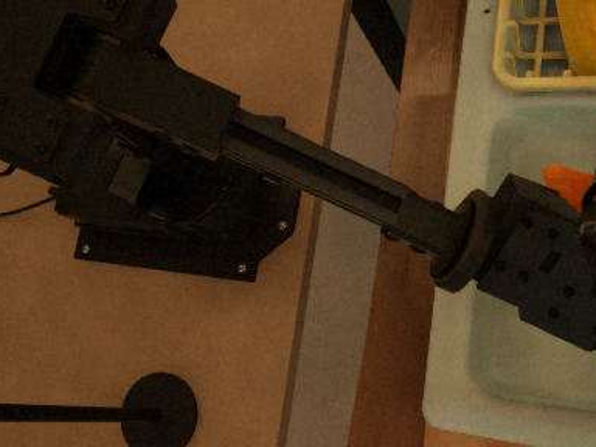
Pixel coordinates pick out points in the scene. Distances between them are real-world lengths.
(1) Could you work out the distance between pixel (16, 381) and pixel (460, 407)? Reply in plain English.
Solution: The actual distance between pixel (16, 381) and pixel (460, 407) is close to 46.5 centimeters.
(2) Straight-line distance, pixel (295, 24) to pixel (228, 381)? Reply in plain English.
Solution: The vector from pixel (295, 24) to pixel (228, 381) has a length of 34.5 centimeters.
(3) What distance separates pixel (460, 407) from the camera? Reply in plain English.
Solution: Measured from the camera, pixel (460, 407) is 47.6 centimeters away.
